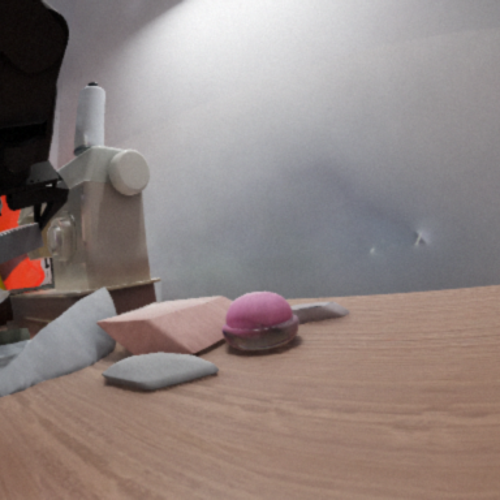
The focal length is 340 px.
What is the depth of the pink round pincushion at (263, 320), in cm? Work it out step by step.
Physical span ~ 6.2 cm
Edge pixels: (225, 320), (299, 320)
Span in pixels = 299 - 225 = 74 px
Depth = focal length * physical span / span in pixels = 340 * 6.2 / 74 = 28.5 cm
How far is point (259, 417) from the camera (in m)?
0.153
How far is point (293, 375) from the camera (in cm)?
20.6
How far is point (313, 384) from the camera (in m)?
0.188
